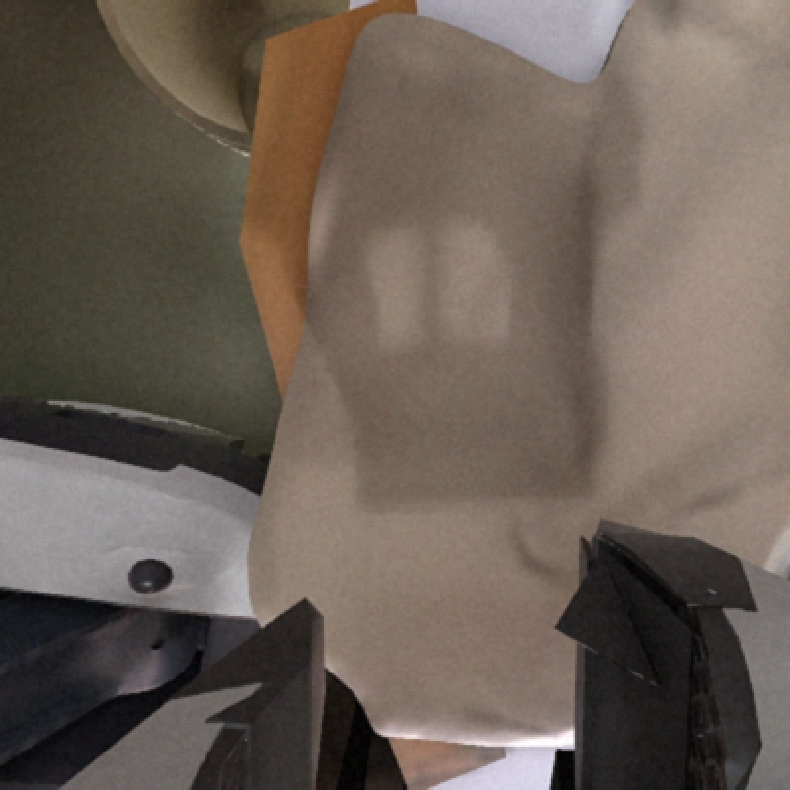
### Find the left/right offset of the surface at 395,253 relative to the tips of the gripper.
Around 1.4cm left.

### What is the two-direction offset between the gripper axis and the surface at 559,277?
Shift 3.3cm right and 7.7cm up.

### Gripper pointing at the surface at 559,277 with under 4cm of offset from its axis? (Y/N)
N.

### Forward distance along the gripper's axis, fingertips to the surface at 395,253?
Approx. 4.8cm.

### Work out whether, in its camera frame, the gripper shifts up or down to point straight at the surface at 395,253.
Up, in its own frame.

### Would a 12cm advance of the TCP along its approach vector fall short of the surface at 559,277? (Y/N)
N.

